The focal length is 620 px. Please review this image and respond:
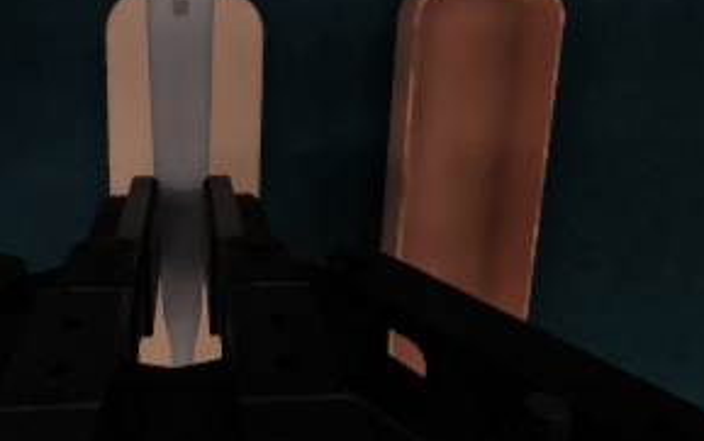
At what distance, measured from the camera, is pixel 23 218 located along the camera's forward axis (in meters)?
0.19

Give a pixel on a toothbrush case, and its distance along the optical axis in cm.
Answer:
[459, 210], 23.2 cm

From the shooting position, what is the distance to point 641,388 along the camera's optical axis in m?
0.09

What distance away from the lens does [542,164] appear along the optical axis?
0.684 ft

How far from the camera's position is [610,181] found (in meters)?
0.25

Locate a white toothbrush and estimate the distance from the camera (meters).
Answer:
(181,152), 0.140 meters

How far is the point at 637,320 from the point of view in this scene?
27.1 centimetres

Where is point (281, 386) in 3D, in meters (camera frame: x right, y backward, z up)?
(-0.009, -0.074, -0.018)

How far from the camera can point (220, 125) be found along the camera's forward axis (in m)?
0.20

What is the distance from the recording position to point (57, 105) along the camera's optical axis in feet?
0.60

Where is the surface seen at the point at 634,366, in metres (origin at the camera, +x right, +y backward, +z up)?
(0.104, -0.278, -0.052)

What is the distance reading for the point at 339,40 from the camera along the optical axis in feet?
0.66
